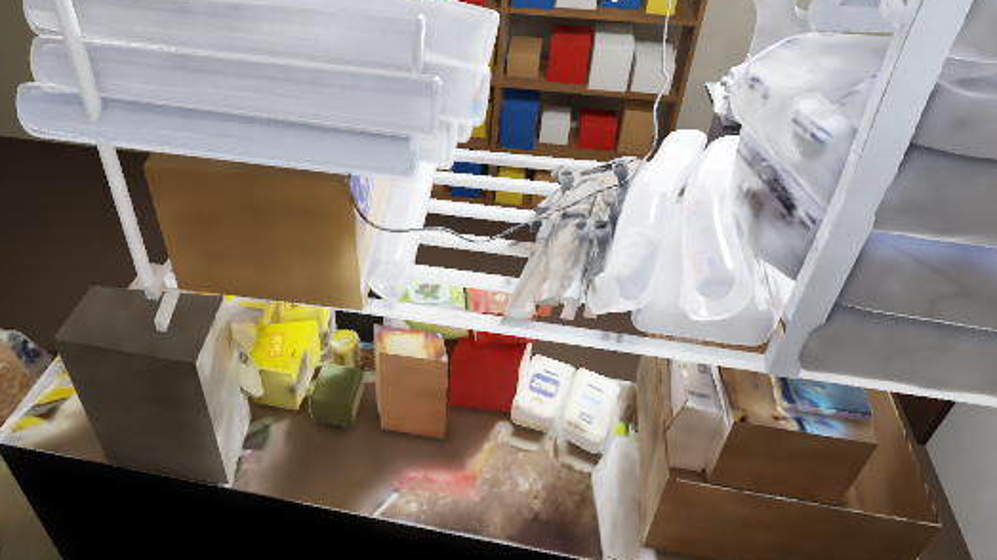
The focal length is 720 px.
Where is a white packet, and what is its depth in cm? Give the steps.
Location: (590, 435)
Endpoints: (577, 445), (599, 375)
Size in pixels = sqrt((599 - 577)^2 + (445 - 375)^2) = 73 px
True size ≈ 16.8 cm
Depth = focal length * true size / size in pixels = 720 * 16.8 / 73 = 165.7 cm
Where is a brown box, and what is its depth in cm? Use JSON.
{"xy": [765, 448], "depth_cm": 139.7}
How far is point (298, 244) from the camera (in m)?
1.056
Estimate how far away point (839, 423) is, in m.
1.363
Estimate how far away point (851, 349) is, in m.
0.947
